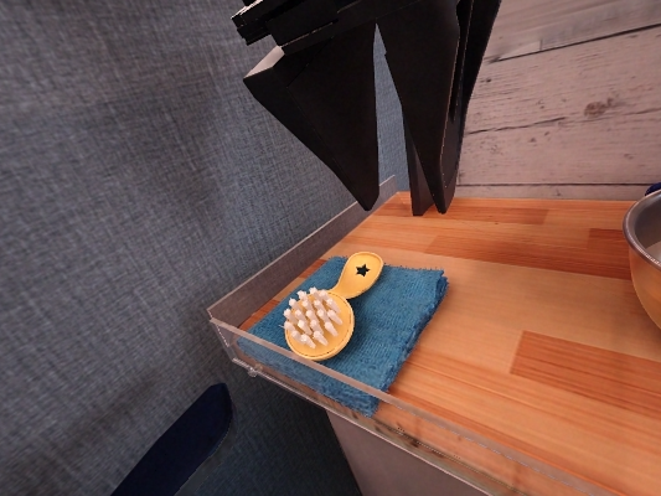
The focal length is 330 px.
Work out which of the yellow brush at (x=314, y=325) and the spot at (x=458, y=34) is closer to the camera. Tell me briefly.
Answer:
The spot at (x=458, y=34) is the nearer one.
Estimate, in the real 3D scene, the distance from the yellow brush at (x=314, y=325) to the spot at (x=363, y=293). Report lengths in m. A rough figure will do. Tell me briefly.
Answer:
Straight line: 0.06 metres.
What's the z-distance of the spot at (x=254, y=36) from the camera in m? A rough figure will do. Tell me briefly.
Answer:
Approximately 0.13 metres.
